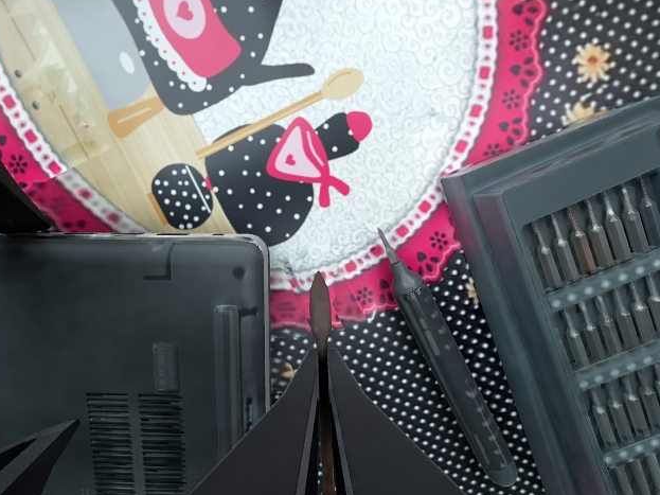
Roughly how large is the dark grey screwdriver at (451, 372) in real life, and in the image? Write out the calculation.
Real size ≈ 13.3 cm
Edge pixels: (396, 261), (508, 486)
Apparent size = √((508 − 396)² + (486 − 261)²) = 251 px
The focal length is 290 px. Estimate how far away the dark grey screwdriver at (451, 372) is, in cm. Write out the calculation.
Depth = focal length × real size / apparent size = 290 × 13.3 / 251 = 15.4 cm
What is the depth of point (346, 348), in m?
0.161
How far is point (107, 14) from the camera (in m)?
0.139
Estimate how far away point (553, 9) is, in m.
0.138
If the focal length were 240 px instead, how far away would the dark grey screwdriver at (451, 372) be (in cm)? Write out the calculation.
Depth = focal length × real size / apparent size = 240 × 13.3 / 251 = 12.7 cm
